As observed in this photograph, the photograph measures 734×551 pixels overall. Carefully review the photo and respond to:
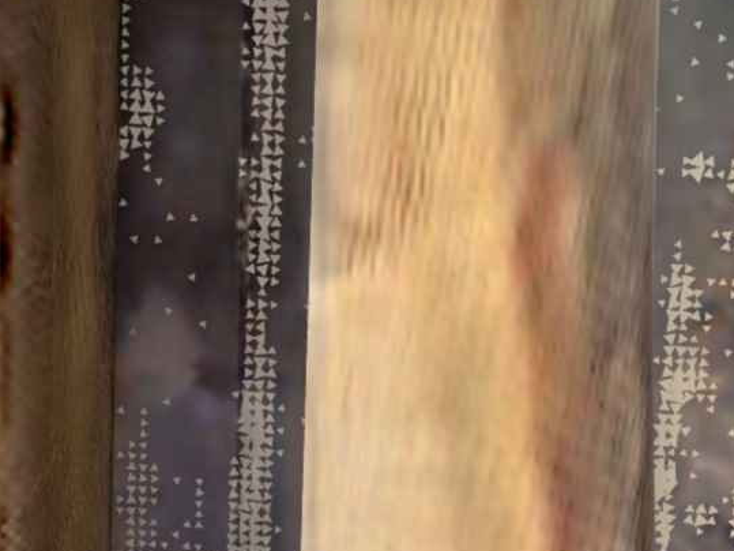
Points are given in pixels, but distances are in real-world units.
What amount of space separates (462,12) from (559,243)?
27mm

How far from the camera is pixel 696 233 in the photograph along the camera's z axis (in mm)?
243

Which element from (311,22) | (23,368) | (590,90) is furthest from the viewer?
(311,22)

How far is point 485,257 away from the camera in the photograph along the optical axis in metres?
0.138

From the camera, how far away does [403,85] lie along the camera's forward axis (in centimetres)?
13.7

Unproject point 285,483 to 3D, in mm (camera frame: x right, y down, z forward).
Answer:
(-16, 40, 253)

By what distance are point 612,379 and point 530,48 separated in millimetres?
42

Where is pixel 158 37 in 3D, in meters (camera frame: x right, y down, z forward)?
(-0.038, -0.043, 0.244)

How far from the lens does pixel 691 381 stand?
246mm

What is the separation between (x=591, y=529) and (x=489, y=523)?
0.060ft

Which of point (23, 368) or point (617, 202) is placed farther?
point (23, 368)

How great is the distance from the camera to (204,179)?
0.247m

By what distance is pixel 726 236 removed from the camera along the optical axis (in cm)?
24.3

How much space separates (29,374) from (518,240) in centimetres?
9.6

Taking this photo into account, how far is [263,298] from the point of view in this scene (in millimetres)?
249

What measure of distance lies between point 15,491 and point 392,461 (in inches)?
3.43

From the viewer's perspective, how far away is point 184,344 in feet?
0.824

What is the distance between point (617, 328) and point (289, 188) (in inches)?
4.02

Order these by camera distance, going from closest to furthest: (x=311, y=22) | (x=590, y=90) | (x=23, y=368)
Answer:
1. (x=590, y=90)
2. (x=23, y=368)
3. (x=311, y=22)

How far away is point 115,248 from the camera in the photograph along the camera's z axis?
0.811 feet

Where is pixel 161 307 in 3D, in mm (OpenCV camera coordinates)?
(-39, 6, 250)
